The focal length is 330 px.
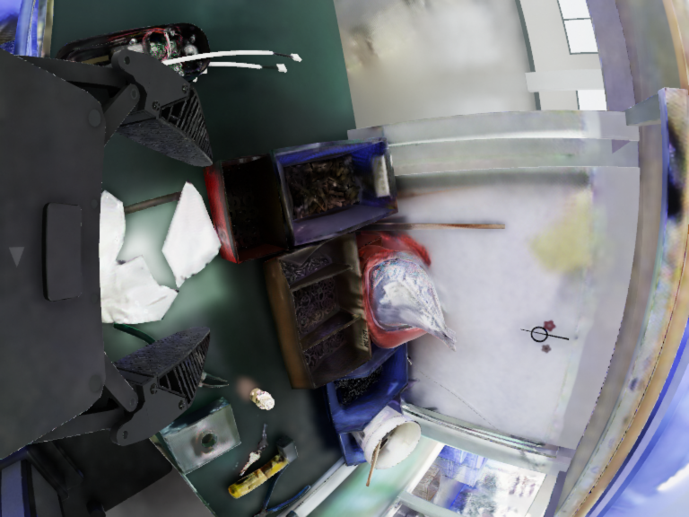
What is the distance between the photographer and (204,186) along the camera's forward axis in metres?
0.380

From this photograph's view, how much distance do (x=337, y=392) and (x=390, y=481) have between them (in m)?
0.551

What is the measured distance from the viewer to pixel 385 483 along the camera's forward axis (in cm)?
84.8

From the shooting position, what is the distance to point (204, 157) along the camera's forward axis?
0.157 meters

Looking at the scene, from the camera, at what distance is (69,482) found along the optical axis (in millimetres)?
496

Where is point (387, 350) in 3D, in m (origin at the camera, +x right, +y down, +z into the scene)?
(0.083, 0.178, 0.614)

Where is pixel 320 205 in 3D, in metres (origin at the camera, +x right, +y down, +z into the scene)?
(-0.037, -0.082, 0.498)

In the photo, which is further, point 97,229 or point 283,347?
point 283,347

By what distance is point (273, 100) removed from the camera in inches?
17.34

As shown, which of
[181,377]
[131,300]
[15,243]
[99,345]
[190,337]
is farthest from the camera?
[131,300]

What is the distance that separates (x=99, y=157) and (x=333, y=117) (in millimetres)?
527

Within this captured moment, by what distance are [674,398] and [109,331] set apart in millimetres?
575

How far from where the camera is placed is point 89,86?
0.238ft

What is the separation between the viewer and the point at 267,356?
0.482m

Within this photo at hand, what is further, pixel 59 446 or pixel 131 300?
pixel 59 446

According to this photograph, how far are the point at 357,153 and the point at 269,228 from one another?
205mm

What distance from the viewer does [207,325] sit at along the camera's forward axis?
0.400 m

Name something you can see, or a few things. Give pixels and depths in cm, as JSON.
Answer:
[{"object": "red box", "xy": [268, 216], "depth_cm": 43.0}, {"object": "clear plastic bag", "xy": [410, 295], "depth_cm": 50.1}]
